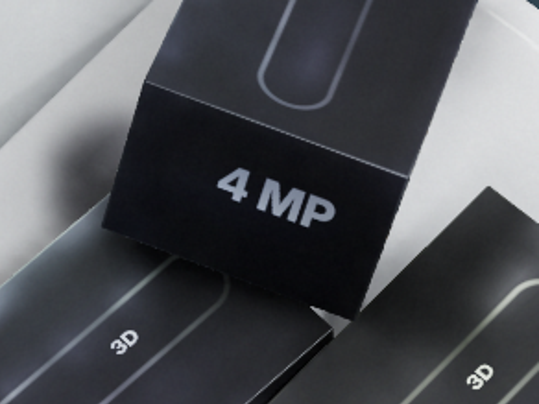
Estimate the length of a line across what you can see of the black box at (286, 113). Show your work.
Real span ≈ 10.1 cm
Edge pixels: (151, 62), (417, 162)
Apparent span = √((417 - 151)² + (162 - 62)²) = 284 px
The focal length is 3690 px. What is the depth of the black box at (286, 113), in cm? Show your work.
Depth = focal length × real span / apparent span = 3690 × 10.1 / 284 = 131.2 cm
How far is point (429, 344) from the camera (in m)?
1.353
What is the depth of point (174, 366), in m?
1.361
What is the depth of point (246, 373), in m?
1.356
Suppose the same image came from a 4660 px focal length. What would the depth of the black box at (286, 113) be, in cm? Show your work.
Depth = focal length × real span / apparent span = 4660 × 10.1 / 284 = 165.7 cm
